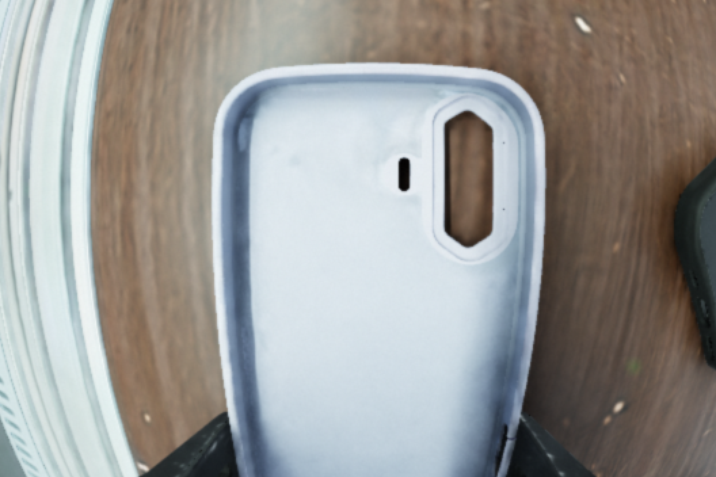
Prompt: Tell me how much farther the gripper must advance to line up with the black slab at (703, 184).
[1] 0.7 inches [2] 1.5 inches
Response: [1] 0.7 inches

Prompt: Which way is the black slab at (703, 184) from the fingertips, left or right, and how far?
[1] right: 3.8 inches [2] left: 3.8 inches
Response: [1] right: 3.8 inches

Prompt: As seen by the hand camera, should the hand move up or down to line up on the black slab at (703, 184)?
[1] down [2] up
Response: [2] up

